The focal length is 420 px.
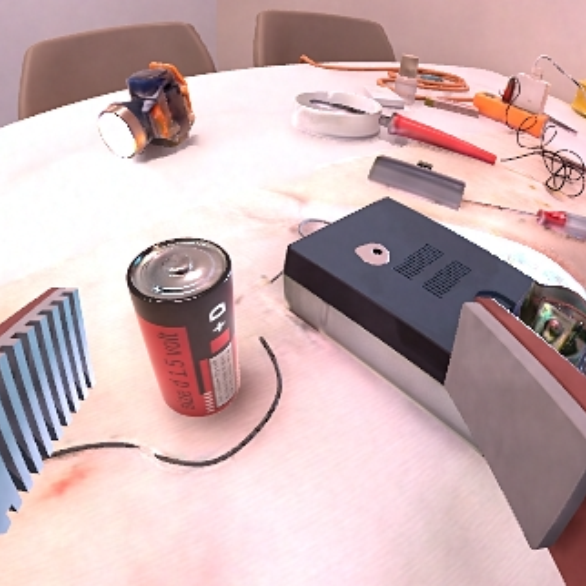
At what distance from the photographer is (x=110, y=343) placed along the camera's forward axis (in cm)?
16.9

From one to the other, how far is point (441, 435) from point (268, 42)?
0.951 meters

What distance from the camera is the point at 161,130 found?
316 mm

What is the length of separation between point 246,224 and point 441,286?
0.416 feet

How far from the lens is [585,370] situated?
0.129m

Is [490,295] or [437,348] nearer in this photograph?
[437,348]

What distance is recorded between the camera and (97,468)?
4.93 inches

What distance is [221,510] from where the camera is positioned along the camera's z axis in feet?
0.389

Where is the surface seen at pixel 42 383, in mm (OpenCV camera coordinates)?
(-38, 13, 54)

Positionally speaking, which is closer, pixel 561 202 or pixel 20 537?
pixel 20 537

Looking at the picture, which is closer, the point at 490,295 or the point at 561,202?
the point at 490,295

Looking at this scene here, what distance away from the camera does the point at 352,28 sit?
3.239 feet

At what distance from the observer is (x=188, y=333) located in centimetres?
11.5

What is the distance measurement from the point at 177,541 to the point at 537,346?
0.114m

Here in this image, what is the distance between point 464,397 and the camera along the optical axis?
6.7 centimetres

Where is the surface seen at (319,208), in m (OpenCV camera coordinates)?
(0.017, -0.054, 0.261)

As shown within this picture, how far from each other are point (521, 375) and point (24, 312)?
7.5 cm
